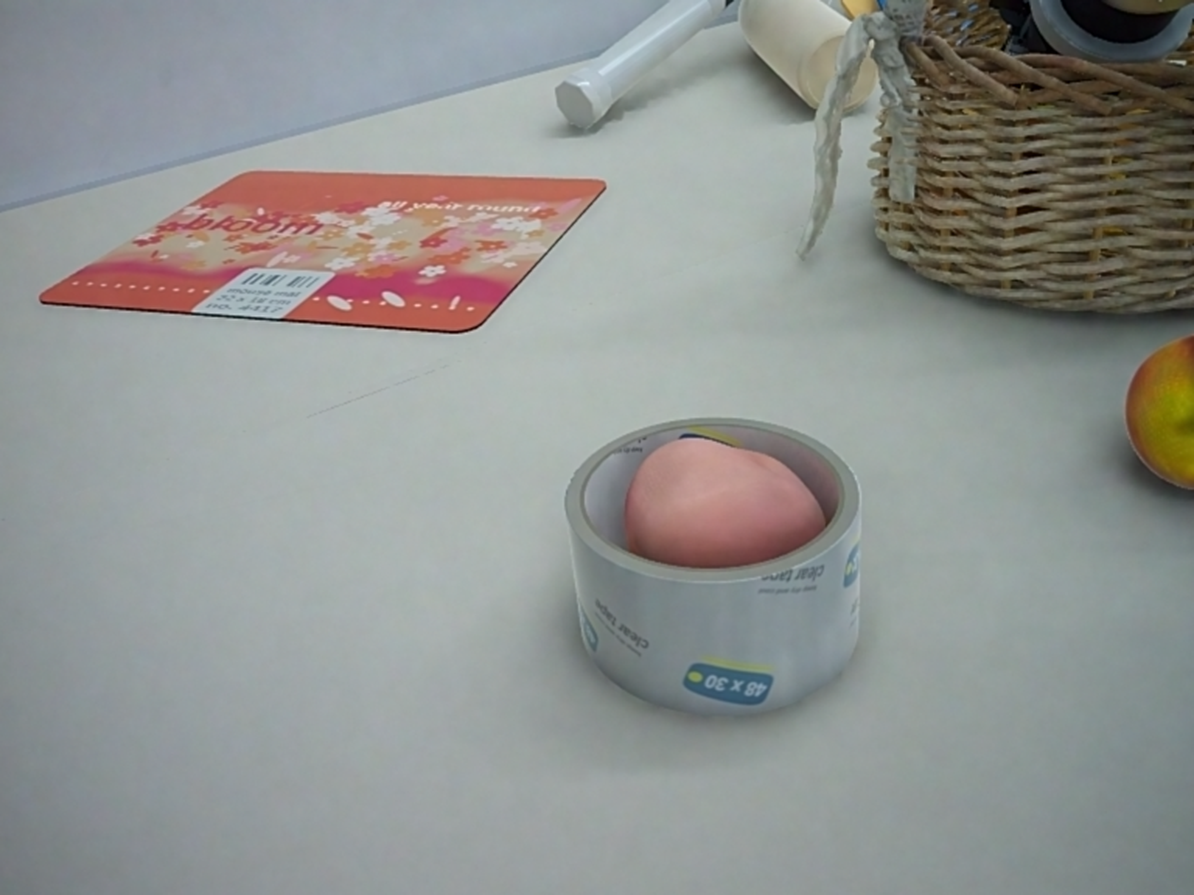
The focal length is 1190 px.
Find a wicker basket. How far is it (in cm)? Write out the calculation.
Location: (988, 240)
Endpoints: (993, 297), (1015, 56)
Size in the image = sqrt((1015 - 993)^2 + (297 - 56)^2) = 242 px
Actual size: about 10.4 cm
Depth = focal length * actual size / size in the image = 1190 * 10.4 / 242 = 51.1 cm
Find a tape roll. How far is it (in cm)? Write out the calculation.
Location: (656, 616)
Endpoints: (572, 567), (859, 567)
Size in the image = 859 - 572 = 287 px
Actual size: about 8.1 cm
Depth = focal length * actual size / size in the image = 1190 * 8.1 / 287 = 33.6 cm
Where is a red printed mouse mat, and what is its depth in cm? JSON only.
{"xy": [369, 247], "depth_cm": 66.9}
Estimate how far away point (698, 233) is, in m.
0.645
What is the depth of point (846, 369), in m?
0.503
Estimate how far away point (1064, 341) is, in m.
0.505
